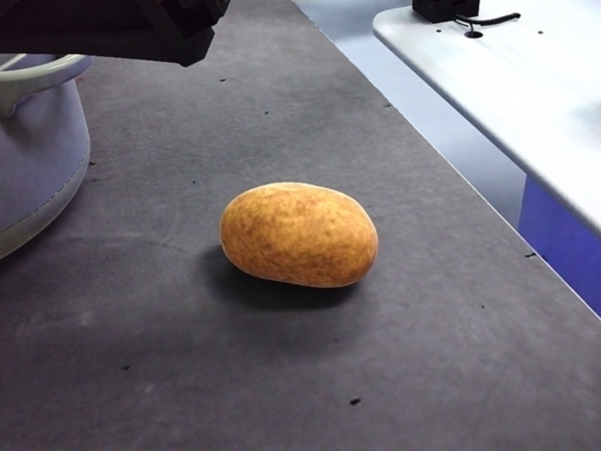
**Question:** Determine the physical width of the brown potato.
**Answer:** around 5.8 cm

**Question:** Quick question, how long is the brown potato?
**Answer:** around 9.3 cm

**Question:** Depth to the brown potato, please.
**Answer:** around 37.5 cm

